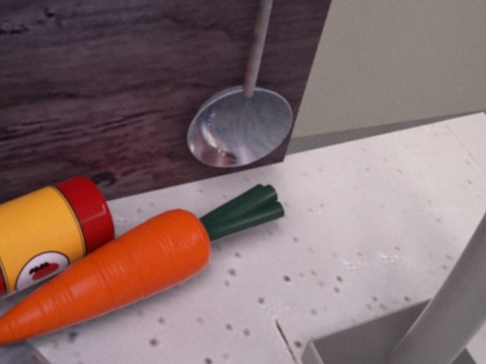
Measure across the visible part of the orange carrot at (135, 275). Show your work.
Physical span ≈ 2.7 cm
Opposite edges: (117, 237), (146, 297)
Span in the image = √((146 - 117)² + (297 - 237)²) = 67 px
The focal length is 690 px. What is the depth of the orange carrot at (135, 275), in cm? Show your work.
Depth = focal length · physical span / span in the image = 690 · 2.7 / 67 = 27.8 cm
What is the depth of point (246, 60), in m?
0.296
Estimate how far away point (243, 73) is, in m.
0.302
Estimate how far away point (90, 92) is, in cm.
26.9
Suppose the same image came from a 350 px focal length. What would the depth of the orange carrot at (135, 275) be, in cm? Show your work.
Depth = focal length · physical span / span in the image = 350 · 2.7 / 67 = 14.1 cm
